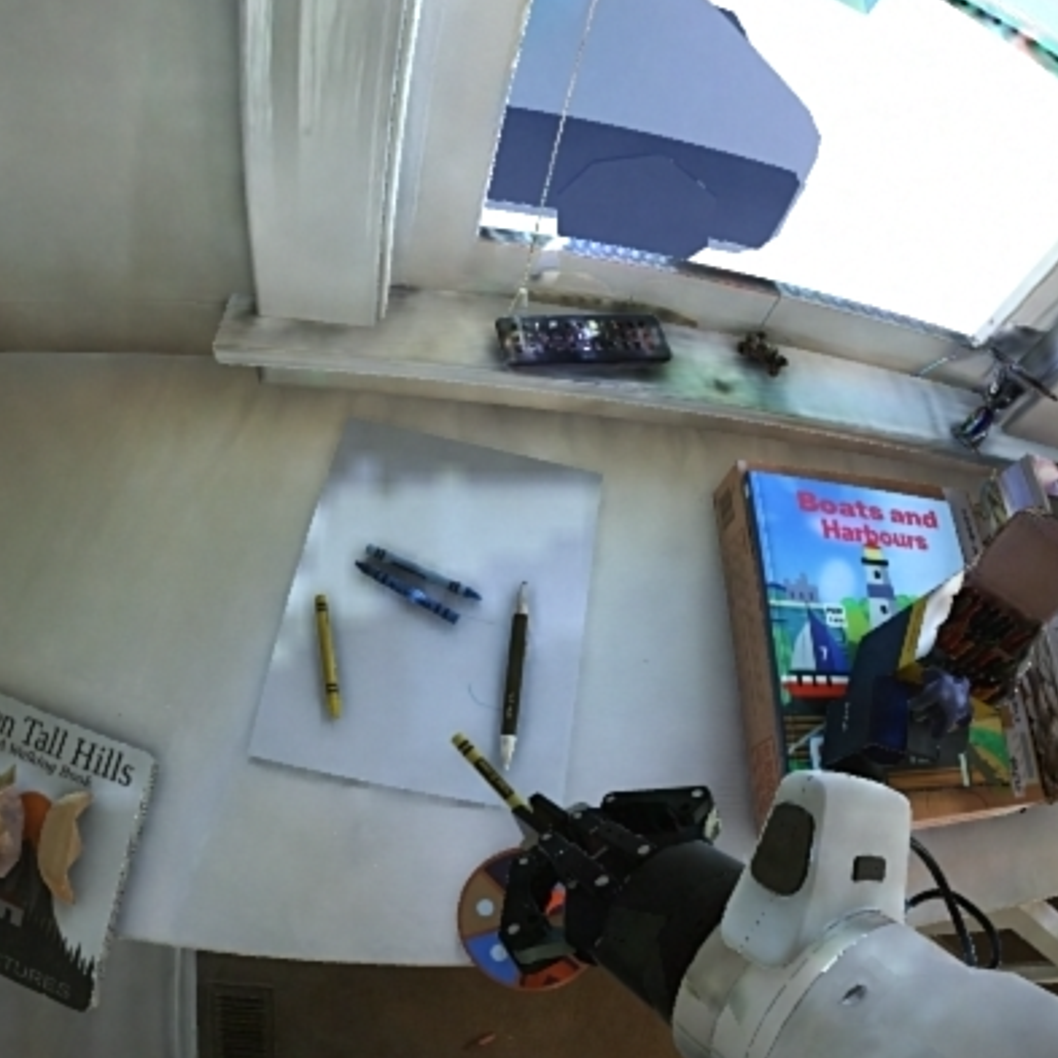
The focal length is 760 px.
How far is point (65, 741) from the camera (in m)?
0.402
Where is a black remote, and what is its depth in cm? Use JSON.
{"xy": [620, 332], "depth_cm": 57.7}
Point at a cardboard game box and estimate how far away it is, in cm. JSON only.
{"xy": [730, 539], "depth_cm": 60.8}
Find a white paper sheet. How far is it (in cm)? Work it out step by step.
Pixel: (424, 512)
Endpoints: (293, 584), (581, 648)
Span in pixels = √((581 − 293)² + (648 − 584)²) = 295 px
Physical span ≈ 21.5 cm
Distance = focal length × physical span / span in pixels = 760 × 21.5 / 295 = 55.4 cm
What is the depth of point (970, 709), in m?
0.411
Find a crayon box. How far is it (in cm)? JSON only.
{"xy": [1048, 561], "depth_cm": 42.7}
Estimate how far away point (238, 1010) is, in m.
1.187
